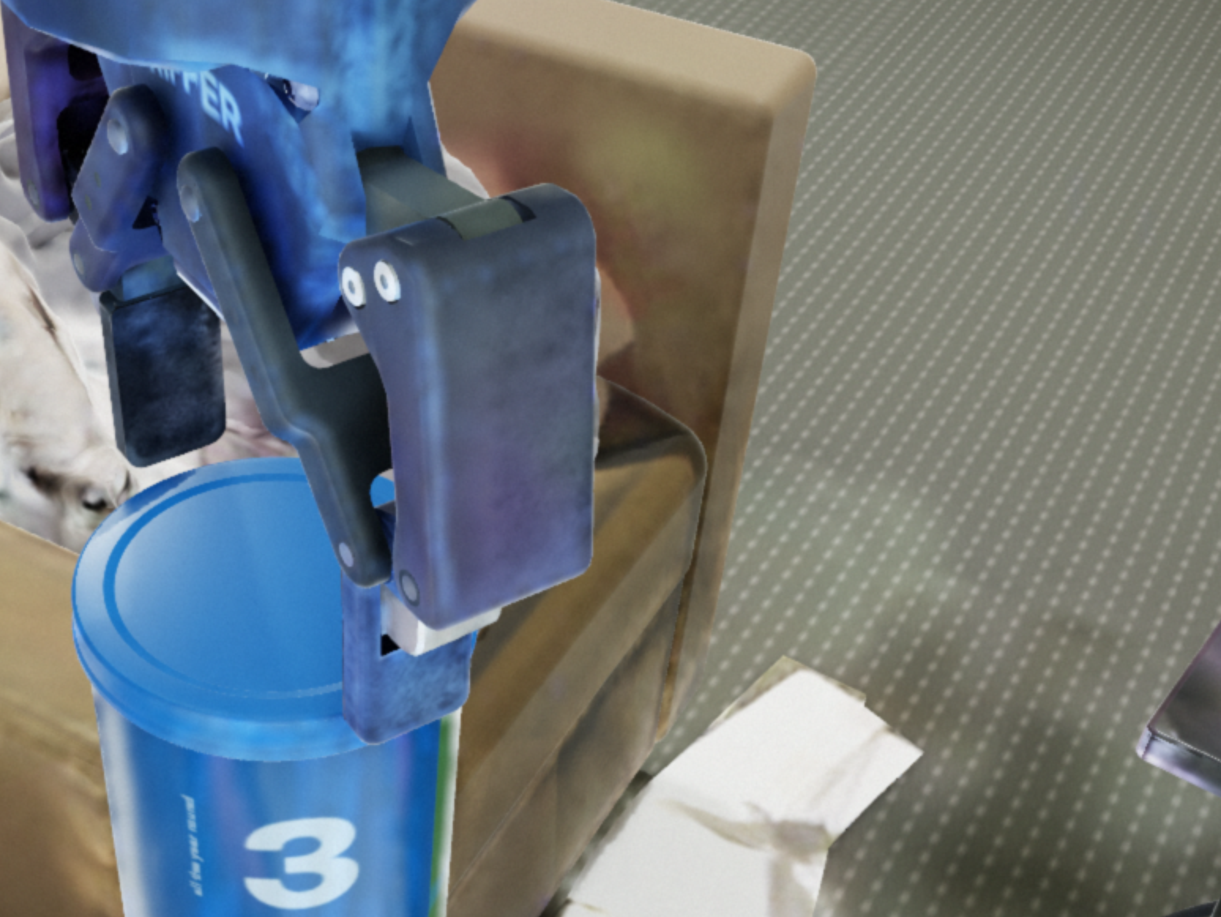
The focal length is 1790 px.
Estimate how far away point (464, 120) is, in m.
1.266
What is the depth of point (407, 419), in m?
0.238
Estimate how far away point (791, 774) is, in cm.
167.2
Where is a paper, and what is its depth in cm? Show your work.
Pixel: (720, 808)
Opposite edges: (643, 787), (820, 881)
Apparent span = √((820 - 643)² + (881 - 787)²) = 200 px
True span ≈ 18.1 cm
Distance = focal length × true span / apparent span = 1790 × 18.1 / 200 = 162.0 cm
